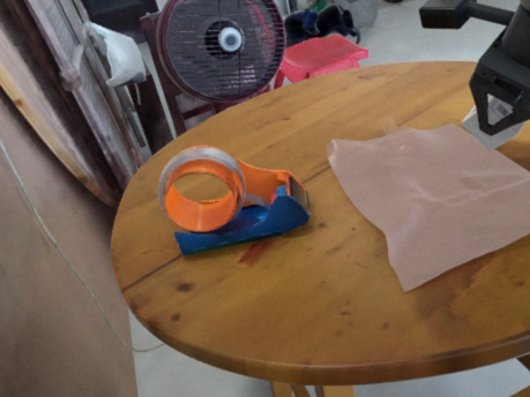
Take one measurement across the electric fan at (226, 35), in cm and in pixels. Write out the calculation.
True size ~ 30.7 cm
Edges: (163, 64), (280, 12)
Apparent size = sqrt((280 - 163)**2 + (64 - 12)**2) = 128 px
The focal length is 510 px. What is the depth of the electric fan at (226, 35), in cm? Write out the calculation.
Distance from the camera = focal length * true size / apparent size = 510 * 30.7 / 128 = 122.3 cm
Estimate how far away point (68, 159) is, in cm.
121.9
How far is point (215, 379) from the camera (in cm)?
107.5
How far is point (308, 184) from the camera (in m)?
0.622
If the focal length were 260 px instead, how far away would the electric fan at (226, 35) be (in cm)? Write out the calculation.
Distance from the camera = focal length * true size / apparent size = 260 * 30.7 / 128 = 62.4 cm
